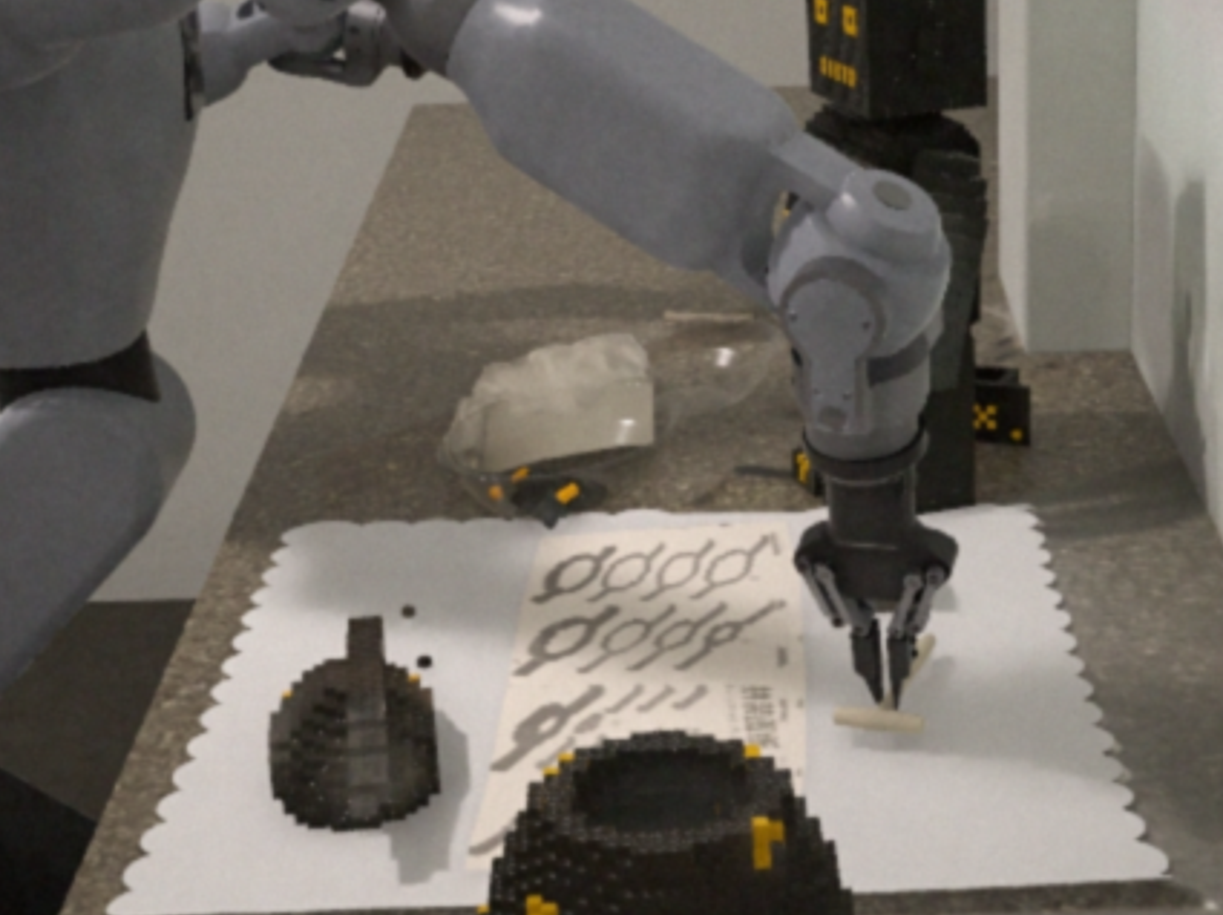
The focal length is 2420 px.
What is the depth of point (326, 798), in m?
1.367
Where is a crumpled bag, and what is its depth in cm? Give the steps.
Pixel: (545, 387)
Opposite edges: (472, 393), (650, 365)
Span in pixels = sqrt((650 - 472)^2 + (393 - 365)^2) = 180 px
True span: about 14.9 cm
Distance = focal length * true span / span in pixels = 2420 * 14.9 / 180 = 200.3 cm
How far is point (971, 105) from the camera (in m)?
1.714
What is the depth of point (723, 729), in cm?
146.2
